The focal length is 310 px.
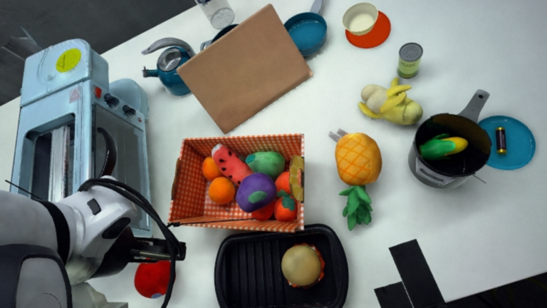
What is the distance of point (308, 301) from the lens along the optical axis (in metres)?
0.572

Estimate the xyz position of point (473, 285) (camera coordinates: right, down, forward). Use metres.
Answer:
(0.327, 0.215, 0.512)

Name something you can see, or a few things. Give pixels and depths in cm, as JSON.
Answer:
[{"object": "pineapple plushie", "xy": [350, 156], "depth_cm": 55.8}, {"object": "brown panel", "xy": [271, 65], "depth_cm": 70.4}, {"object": "yellow banana plushie", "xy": [388, 100], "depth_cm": 60.2}, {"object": "blue plate", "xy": [518, 145], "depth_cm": 55.8}, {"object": "purple eggplant plushie", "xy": [263, 194], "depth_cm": 56.0}]

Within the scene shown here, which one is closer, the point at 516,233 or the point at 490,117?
the point at 516,233

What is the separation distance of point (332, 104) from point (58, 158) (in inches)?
22.74

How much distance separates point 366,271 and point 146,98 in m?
0.689

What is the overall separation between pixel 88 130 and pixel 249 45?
1.205 ft

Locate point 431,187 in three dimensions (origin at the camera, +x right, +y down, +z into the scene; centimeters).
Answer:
(28.2, 5.9, 55.8)

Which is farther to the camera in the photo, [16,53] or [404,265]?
[16,53]

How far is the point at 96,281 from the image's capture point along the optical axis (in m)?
0.718

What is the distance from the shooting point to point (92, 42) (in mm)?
1334

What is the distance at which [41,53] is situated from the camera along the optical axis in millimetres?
716

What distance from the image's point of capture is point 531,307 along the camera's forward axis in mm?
1070

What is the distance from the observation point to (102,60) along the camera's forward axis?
0.718 metres

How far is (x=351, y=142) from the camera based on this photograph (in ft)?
1.846

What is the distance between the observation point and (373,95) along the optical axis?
61.6 centimetres

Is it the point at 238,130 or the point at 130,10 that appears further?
the point at 130,10

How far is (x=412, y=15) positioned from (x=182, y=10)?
106.0cm
